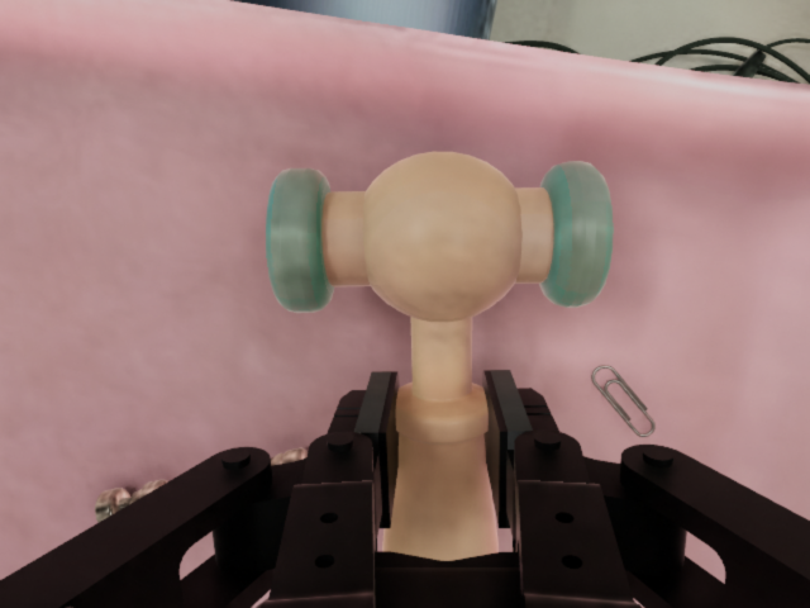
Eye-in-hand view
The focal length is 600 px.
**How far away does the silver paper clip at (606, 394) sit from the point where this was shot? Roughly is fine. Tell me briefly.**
Its depth is about 0.19 m.

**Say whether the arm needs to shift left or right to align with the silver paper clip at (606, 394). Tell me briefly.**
Right for the silver paper clip at (606, 394).

